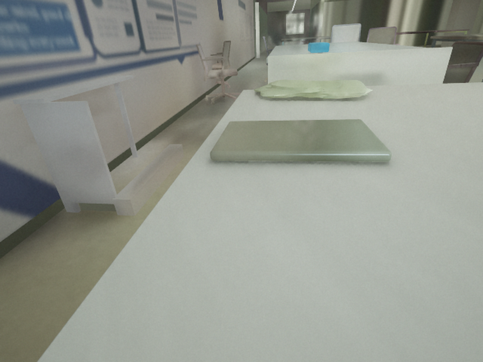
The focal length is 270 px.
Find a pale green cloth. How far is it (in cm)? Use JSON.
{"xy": [352, 90], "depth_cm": 55.9}
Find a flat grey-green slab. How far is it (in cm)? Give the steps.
Position in the image: (318, 135)
Edge pixels: (217, 140), (381, 140)
Size in the image = 381 - 217 = 164 px
Actual size ≈ 19.4 cm
Distance = focal length * actual size / size in the image = 270 * 19.4 / 164 = 31.9 cm
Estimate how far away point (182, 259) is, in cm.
17.6
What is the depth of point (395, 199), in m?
0.22
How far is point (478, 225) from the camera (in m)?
0.19
